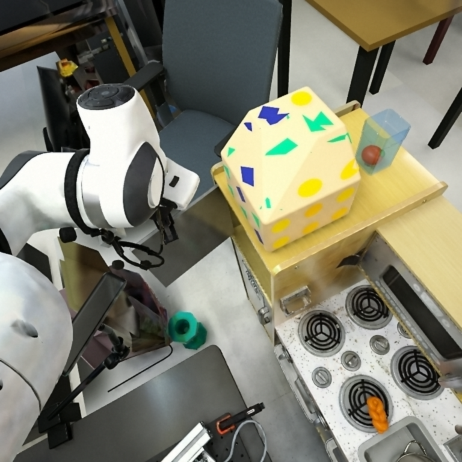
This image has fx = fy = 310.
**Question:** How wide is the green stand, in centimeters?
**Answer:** About 12.6cm across.

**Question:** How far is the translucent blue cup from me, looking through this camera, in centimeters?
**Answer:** Looks like 61.6cm.

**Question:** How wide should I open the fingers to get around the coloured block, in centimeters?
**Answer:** 22.9cm or so.

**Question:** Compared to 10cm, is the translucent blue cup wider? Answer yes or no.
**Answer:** No

